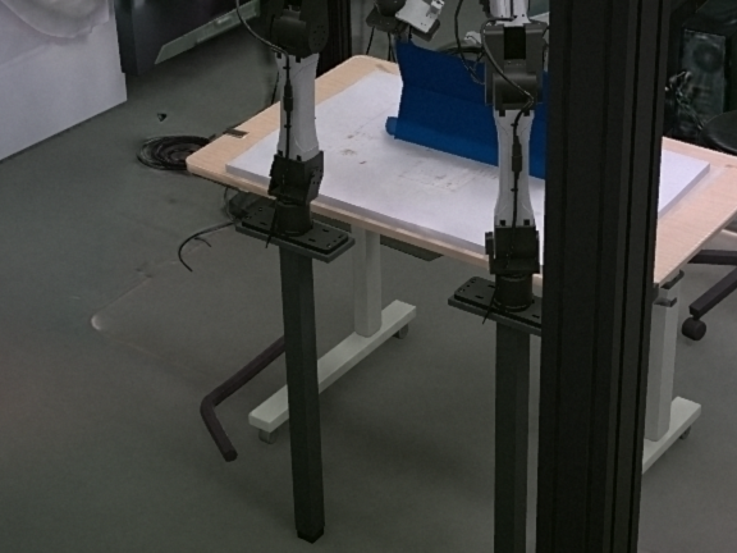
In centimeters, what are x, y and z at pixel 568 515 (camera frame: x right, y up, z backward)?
(20.8, -24.8, -197.1)

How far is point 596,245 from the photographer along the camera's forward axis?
1.80 meters

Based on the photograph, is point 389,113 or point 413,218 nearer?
point 413,218

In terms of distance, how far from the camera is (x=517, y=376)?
10.488 feet

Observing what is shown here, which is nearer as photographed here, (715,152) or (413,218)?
(413,218)

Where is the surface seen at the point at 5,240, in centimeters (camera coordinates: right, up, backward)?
(-92.5, 9.3, -479.3)

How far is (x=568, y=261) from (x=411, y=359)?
2.47m

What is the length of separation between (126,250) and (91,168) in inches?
18.50

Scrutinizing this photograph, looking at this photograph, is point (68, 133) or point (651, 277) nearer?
point (651, 277)

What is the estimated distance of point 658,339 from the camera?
3.72 m

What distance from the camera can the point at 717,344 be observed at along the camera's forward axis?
4.30m

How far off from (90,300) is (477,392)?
3.293 ft

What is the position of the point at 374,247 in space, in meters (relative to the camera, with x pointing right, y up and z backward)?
(0.013, 0.063, -4.111)

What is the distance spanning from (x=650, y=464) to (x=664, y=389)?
158 millimetres

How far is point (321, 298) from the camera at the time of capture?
14.796ft

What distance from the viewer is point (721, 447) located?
396.5 centimetres

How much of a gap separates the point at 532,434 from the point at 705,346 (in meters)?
0.53

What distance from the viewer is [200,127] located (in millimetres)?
5313

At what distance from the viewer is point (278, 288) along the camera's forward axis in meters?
4.55

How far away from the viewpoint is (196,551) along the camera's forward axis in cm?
371.4

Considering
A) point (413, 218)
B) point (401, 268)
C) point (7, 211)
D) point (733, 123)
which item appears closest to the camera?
point (413, 218)

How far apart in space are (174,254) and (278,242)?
138.1 centimetres

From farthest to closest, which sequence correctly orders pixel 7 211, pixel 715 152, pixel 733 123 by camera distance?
pixel 7 211 → pixel 733 123 → pixel 715 152
